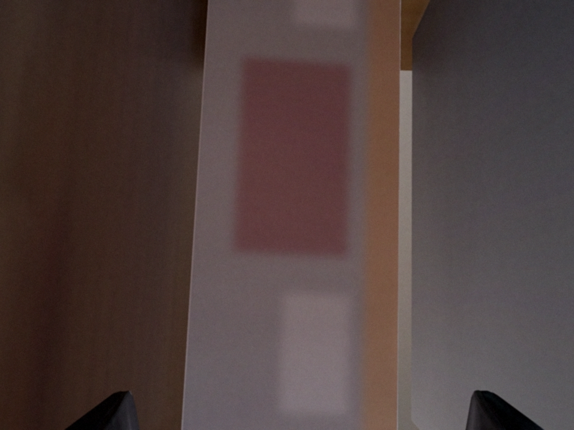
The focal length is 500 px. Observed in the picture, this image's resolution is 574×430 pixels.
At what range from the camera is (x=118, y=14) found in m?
0.144

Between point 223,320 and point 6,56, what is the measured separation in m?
0.063

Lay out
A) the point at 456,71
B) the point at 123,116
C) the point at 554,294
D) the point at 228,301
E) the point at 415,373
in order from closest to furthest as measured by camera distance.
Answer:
the point at 228,301 < the point at 554,294 < the point at 123,116 < the point at 456,71 < the point at 415,373

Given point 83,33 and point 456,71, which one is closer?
point 83,33

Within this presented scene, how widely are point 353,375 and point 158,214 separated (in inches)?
4.59

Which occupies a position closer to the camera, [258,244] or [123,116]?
[258,244]

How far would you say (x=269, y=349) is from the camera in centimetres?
9.3

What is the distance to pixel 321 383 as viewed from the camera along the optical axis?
9.3 centimetres

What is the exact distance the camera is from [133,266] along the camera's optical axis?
16.3cm

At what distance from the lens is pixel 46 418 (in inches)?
4.38

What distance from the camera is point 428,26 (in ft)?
0.832

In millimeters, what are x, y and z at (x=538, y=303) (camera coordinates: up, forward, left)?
(-23, 129, -64)

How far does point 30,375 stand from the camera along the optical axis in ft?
0.341

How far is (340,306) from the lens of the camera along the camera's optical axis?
0.312 feet

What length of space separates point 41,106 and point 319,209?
0.203ft

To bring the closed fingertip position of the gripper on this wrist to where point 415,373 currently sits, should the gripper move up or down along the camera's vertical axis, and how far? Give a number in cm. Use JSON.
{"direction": "down", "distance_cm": 4.2}

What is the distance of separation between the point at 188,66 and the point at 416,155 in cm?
12.6

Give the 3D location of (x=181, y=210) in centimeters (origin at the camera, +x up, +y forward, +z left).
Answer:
(0.2, 22.2, 4.7)

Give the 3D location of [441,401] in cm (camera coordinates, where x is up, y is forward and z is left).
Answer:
(-7.7, 20.9, -6.4)

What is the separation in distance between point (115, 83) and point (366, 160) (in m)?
0.083

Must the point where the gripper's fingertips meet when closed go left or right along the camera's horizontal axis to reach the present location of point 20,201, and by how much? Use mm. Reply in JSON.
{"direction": "left", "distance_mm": 54}

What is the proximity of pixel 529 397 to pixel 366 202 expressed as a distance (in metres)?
0.077

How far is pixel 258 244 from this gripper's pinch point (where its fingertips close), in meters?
0.034

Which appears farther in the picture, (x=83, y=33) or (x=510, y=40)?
(x=510, y=40)

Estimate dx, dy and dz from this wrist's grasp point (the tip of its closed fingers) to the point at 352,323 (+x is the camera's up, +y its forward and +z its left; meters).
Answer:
(0.018, 0.001, -0.010)

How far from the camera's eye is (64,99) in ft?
0.375

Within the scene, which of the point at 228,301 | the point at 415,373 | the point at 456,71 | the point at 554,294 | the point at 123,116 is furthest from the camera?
the point at 415,373
